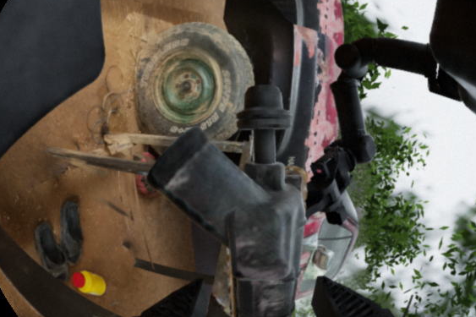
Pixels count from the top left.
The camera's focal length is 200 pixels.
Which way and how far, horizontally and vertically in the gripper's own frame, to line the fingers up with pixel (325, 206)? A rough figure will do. You'd move 0.15 m right and 0.04 m down.
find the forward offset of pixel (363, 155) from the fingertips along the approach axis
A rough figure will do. Approximately 0.33 m.
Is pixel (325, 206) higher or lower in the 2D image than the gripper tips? Pixel (325, 206) is higher in the 2D image.
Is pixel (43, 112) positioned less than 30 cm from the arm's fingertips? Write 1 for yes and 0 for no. 0
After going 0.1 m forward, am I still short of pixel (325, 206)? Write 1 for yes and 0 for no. 1
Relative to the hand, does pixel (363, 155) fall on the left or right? right
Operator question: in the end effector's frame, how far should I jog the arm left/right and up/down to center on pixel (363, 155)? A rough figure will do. You'd move 0.28 m right and 0.06 m up.
